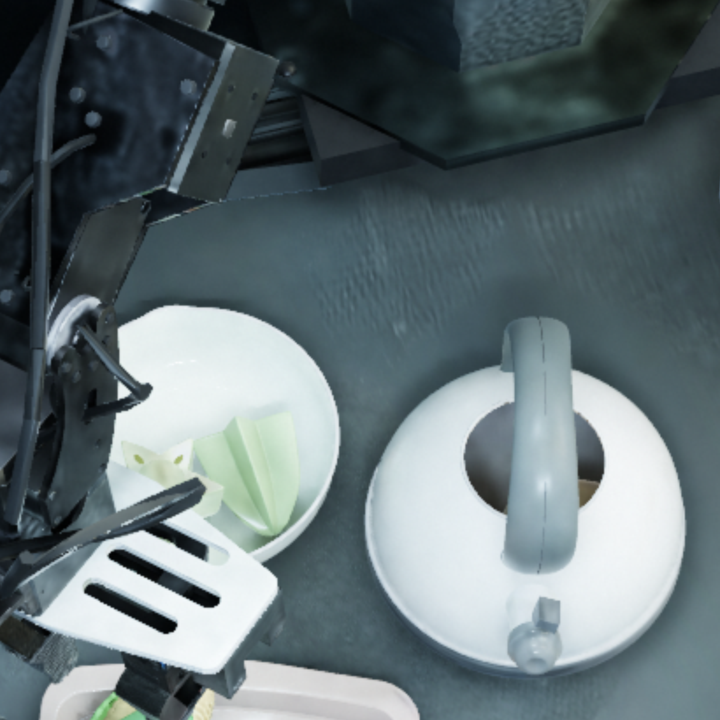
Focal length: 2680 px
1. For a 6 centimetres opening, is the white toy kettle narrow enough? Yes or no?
No.
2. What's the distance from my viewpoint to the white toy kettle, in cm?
96.5
